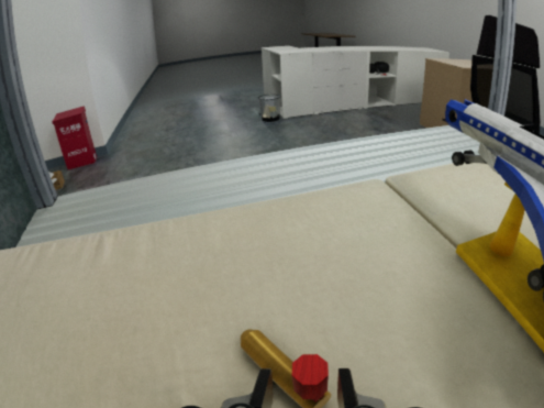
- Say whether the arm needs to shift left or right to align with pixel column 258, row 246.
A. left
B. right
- A
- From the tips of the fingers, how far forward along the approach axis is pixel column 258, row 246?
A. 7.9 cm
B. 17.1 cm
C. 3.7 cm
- B
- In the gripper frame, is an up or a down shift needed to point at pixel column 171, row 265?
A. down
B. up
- B
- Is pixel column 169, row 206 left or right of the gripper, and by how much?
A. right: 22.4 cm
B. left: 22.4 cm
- B
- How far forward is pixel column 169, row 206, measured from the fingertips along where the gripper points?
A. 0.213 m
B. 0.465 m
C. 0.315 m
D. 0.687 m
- C
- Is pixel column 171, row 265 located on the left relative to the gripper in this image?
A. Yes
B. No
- A
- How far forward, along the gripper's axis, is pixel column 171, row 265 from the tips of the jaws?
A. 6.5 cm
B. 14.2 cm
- B
